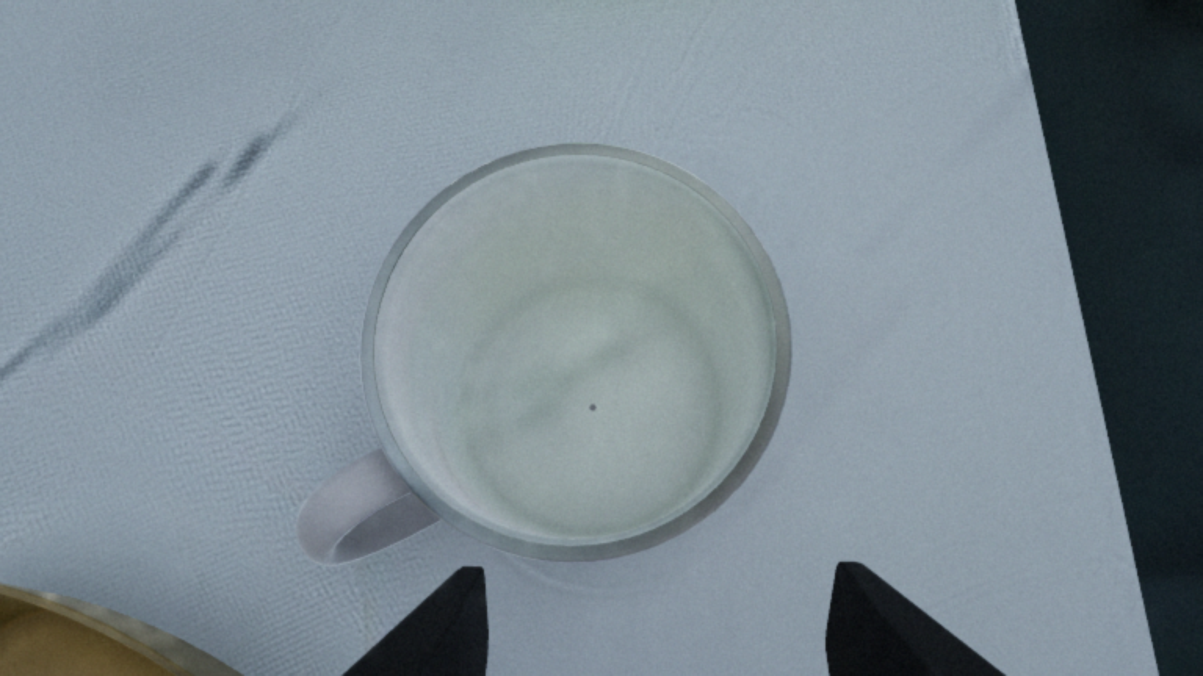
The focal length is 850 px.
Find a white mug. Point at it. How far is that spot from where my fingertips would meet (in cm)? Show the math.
Where the fingertips would meet: at (656, 603), depth ≈ 11.1 cm
White mug: at (632, 332), depth ≈ 25.2 cm
Ahead = object depth - fingertip depth = 25.2 - 11.1 = 14.1 cm
Right of the fingertips ≈ 0.2 cm
Down from the fingertips ≈ -3.6 cm
Straight-line distance = sqrt(ahead^2 + right^2 + down^2) = sqrt(14.1^2 + 0.2^2 + (-3.6)^2) = 14.6 cm
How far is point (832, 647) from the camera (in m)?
0.108
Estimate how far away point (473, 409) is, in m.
0.245
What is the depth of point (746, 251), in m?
0.172
